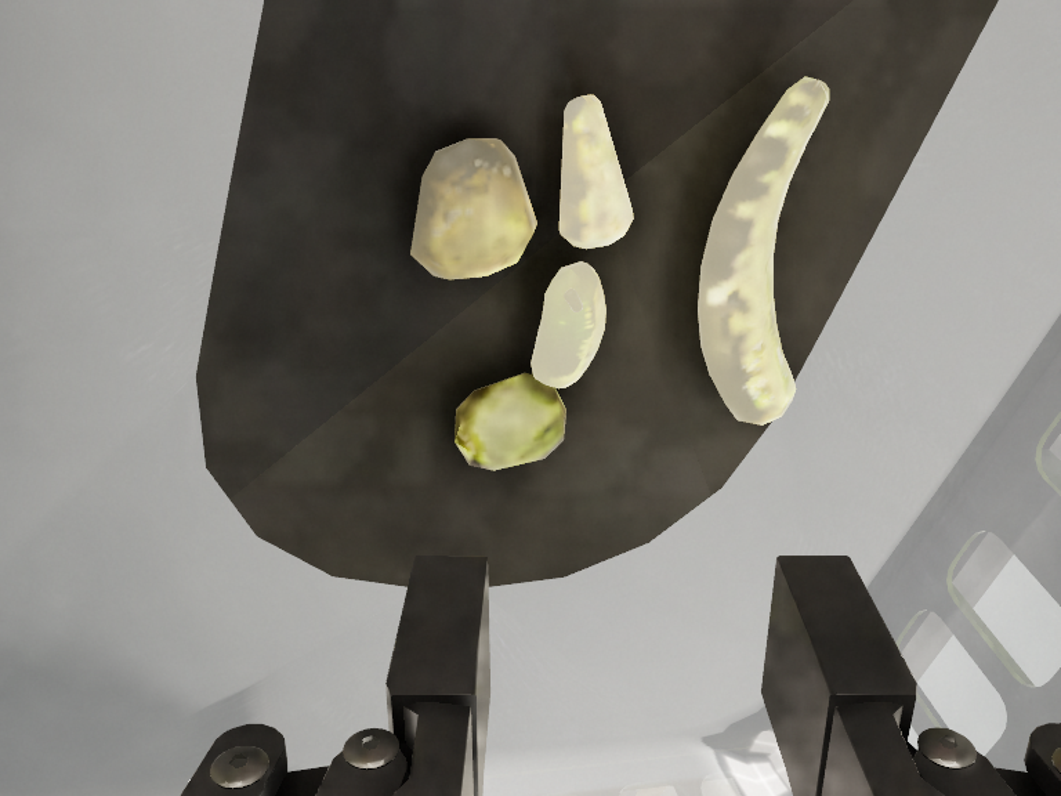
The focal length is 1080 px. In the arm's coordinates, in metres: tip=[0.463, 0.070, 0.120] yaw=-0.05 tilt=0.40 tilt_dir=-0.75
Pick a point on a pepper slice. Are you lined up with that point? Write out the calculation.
Pepper slice: at (470, 239)
Spot straight below the gripper: (401, 164)
Offset right in the image ≈ 0.008 m
Offset up in the image ≈ -0.010 m
Image right, in the arm's axes = (cos(yaw), sin(yaw)) = (cos(-0.05), sin(-0.05)) = (0.999, -0.050)
Image up, in the arm's axes = (-sin(yaw), cos(yaw)) = (0.050, 0.999)
Move = offset right × image right + offset up × image up = 0.008 × (0.999, -0.050) + (-0.010) × (0.050, 0.999) = (0.007, -0.010) m
New position = tip + move = (0.463, 0.070) + (0.007, -0.010) = (0.470, 0.060) m
Length of the move = √(0.007² + (-0.010)²) = 0.012 m
Lined up (within 0.02 m)? 0.012 < 0.02, so yes
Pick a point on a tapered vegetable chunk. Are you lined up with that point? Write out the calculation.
Tapered vegetable chunk: at (597, 191)
Spot straight below the gripper: (401, 164)
Offset right in the image ≈ 0.032 m
Offset up in the image ≈ -0.004 m
Image right, in the arm's axes = (cos(yaw), sin(yaw)) = (cos(-0.05), sin(-0.05)) = (0.999, -0.050)
Image up, in the arm's axes = (-sin(yaw), cos(yaw)) = (0.050, 0.999)
Move = offset right × image right + offset up × image up = 0.032 × (0.999, -0.050) + (-0.004) × (0.050, 0.999) = (0.032, -0.006) m
New position = tip + move = (0.463, 0.070) + (0.032, -0.006) = (0.495, 0.064) m
Length of the move = √(0.032² + (-0.006)²) = 0.033 m
Lined up (within 0.02 m)? 0.033 ≥ 0.02, so no
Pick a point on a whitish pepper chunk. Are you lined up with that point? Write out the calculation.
Whitish pepper chunk: at (567, 357)
Spot straight below the gripper: (401, 164)
Offset right in the image ≈ 0.027 m
Offset up in the image ≈ -0.039 m
Image right, in the arm's axes = (cos(yaw), sin(yaw)) = (cos(-0.05), sin(-0.05)) = (0.999, -0.050)
Image up, in the arm's axes = (-sin(yaw), cos(yaw)) = (0.050, 0.999)
Move = offset right × image right + offset up × image up = 0.027 × (0.999, -0.050) + (-0.039) × (0.050, 0.999) = (0.025, -0.040) m
New position = tip + move = (0.463, 0.070) + (0.025, -0.040) = (0.488, 0.030) m
Length of the move = √(0.025² + (-0.040)²) = 0.047 m
Lined up (within 0.02 m)? 0.047 ≥ 0.02, so no
